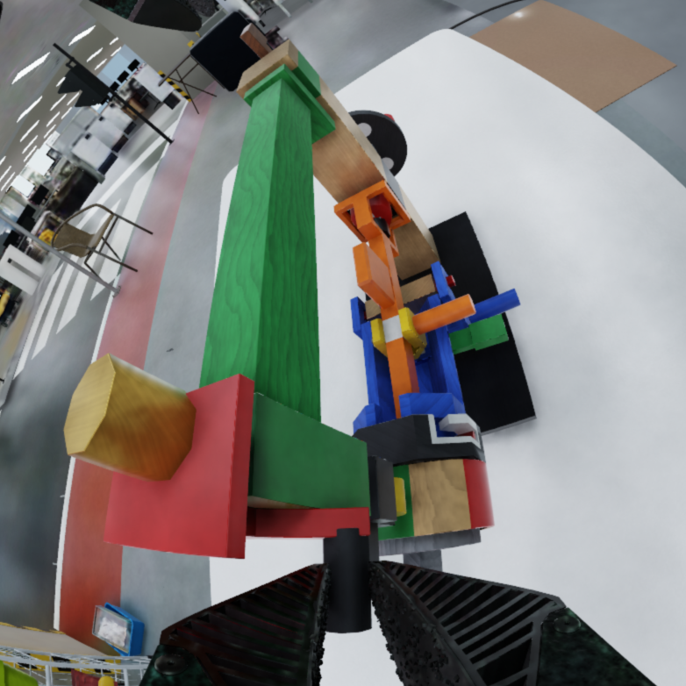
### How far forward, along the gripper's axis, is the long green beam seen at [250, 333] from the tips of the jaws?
0.016 meters

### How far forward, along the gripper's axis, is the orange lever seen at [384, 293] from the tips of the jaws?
0.143 meters

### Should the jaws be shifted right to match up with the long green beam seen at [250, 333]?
no

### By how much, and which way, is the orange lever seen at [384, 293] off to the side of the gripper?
right 0.040 meters

